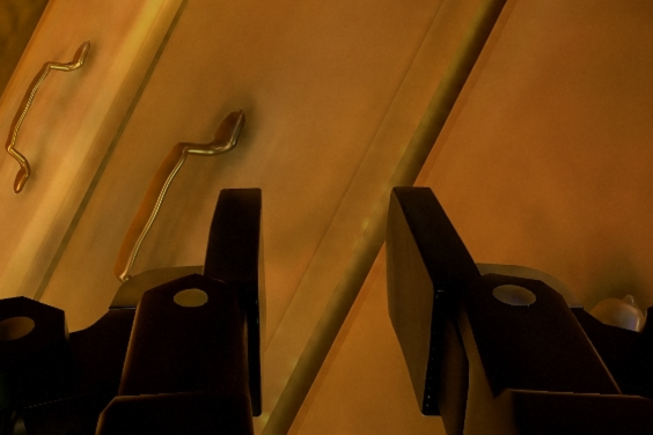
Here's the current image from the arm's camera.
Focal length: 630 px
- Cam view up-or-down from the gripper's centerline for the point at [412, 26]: up
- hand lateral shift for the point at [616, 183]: 76 millimetres to the right
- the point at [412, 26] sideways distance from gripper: 39 millimetres to the right
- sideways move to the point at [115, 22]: 139 millimetres to the left
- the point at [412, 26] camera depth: 234 millimetres
